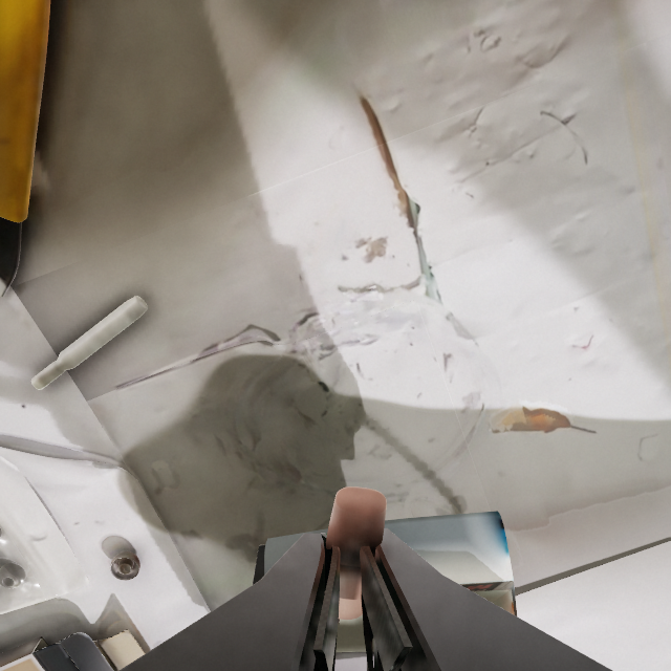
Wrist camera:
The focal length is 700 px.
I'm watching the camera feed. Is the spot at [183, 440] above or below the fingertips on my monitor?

above

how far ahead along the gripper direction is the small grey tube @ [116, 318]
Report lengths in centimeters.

16.1

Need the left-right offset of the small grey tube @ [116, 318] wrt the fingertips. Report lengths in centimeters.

left by 9.2

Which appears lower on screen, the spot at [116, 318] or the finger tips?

the finger tips

